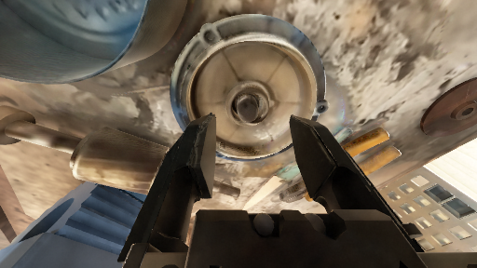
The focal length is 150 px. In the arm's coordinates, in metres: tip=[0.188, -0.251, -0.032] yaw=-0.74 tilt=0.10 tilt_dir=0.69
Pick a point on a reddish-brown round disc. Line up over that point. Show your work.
Reddish-brown round disc: pixel (458, 107)
Where the gripper would land: (250, 113)
Offset right in the picture ~ 0.185 m
Offset up in the picture ~ -0.004 m
Picture right, in the arm's axes = (cos(yaw), sin(yaw)) = (cos(-0.74), sin(-0.74)) = (0.738, -0.674)
Picture up, in the arm's axes = (-sin(yaw), cos(yaw)) = (0.674, 0.738)
Move = offset right * picture right + offset up * picture up = 0.185 * (0.738, -0.674) + (-0.004) * (0.674, 0.738) = (0.134, -0.128) m
New position = tip + move = (0.188, -0.251) + (0.134, -0.128) = (0.322, -0.379) m
Distance to move = sqrt(0.134**2 + (-0.128)**2) = 0.185 m
Lined up before the move (within 0.02 m)? 0.185 >= 0.02, so no
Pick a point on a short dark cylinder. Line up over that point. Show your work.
Short dark cylinder: pixel (246, 101)
Where the gripper would land: (250, 113)
Offset right in the picture ~ -0.004 m
Offset up in the picture ~ 0.007 m
Picture right, in the arm's axes = (cos(yaw), sin(yaw)) = (cos(-0.74), sin(-0.74)) = (0.738, -0.674)
Picture up, in the arm's axes = (-sin(yaw), cos(yaw)) = (0.674, 0.738)
Move = offset right * picture right + offset up * picture up = -0.004 * (0.738, -0.674) + 0.007 * (0.674, 0.738) = (0.002, 0.008) m
New position = tip + move = (0.188, -0.251) + (0.002, 0.008) = (0.190, -0.243) m
Distance to move = sqrt(0.002**2 + 0.008**2) = 0.008 m
Lined up before the move (within 0.02 m)? 0.008 < 0.02, so yes
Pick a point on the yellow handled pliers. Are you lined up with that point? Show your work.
Yellow handled pliers: pixel (376, 138)
Where the gripper would land: (250, 113)
Offset right in the picture ~ 0.121 m
Offset up in the picture ~ -0.032 m
Picture right, in the arm's axes = (cos(yaw), sin(yaw)) = (cos(-0.74), sin(-0.74)) = (0.738, -0.674)
Picture up, in the arm's axes = (-sin(yaw), cos(yaw)) = (0.674, 0.738)
Move = offset right * picture right + offset up * picture up = 0.121 * (0.738, -0.674) + (-0.032) * (0.674, 0.738) = (0.068, -0.105) m
New position = tip + move = (0.188, -0.251) + (0.068, -0.105) = (0.256, -0.356) m
Distance to move = sqrt(0.068**2 + (-0.105)**2) = 0.125 m
Lined up (within 0.02 m)? 0.125 >= 0.02, so no
